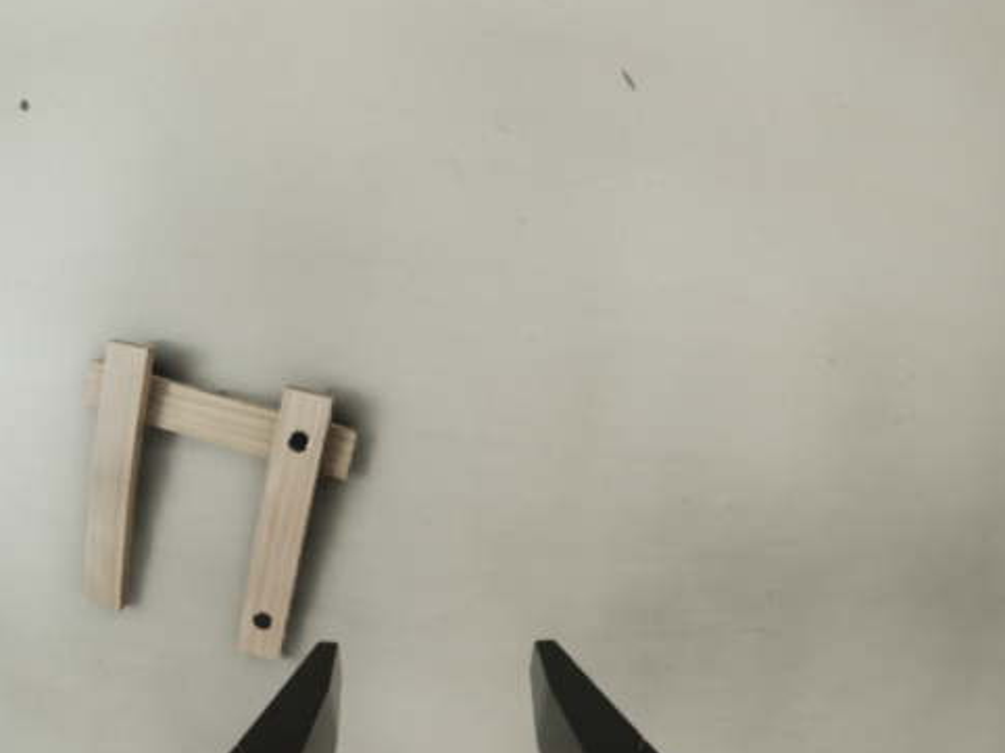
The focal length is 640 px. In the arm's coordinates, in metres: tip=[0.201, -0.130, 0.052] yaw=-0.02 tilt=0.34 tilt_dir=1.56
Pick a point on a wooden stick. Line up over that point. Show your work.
Wooden stick: pixel (301, 484)
Where the gripper would land: (427, 522)
Offset right in the image ~ -0.045 m
Offset up in the image ~ 0.016 m
Image right, in the arm's axes = (cos(yaw), sin(yaw)) = (cos(-0.02), sin(-0.02)) = (1.000, -0.020)
Image up, in the arm's axes = (-sin(yaw), cos(yaw)) = (0.020, 1.000)
Move = offset right * image right + offset up * image up = -0.045 * (1.000, -0.020) + 0.016 * (0.020, 1.000) = (-0.045, 0.017) m
Target = tip + move = (0.201, -0.130) + (-0.045, 0.017) = (0.156, -0.113) m
Length of the move = sqrt((-0.045)**2 + 0.017**2) = 0.048 m
Already lined up (within 0.02 m)? 0.048 >= 0.02, so no
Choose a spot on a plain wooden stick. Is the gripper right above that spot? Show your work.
Plain wooden stick: pixel (113, 503)
Where the gripper would land: (427, 522)
Offset right in the image ~ -0.121 m
Offset up in the image ~ 0.006 m
Image right, in the arm's axes = (cos(yaw), sin(yaw)) = (cos(-0.02), sin(-0.02)) = (1.000, -0.020)
Image up, in the arm's axes = (-sin(yaw), cos(yaw)) = (0.020, 1.000)
Move = offset right * image right + offset up * image up = -0.121 * (1.000, -0.020) + 0.006 * (0.020, 1.000) = (-0.121, 0.008) m
Target = tip + move = (0.201, -0.130) + (-0.121, 0.008) = (0.080, -0.122) m
Length of the move = sqrt((-0.121)**2 + 0.008**2) = 0.121 m
Lined up (within 0.02 m)? 0.121 >= 0.02, so no
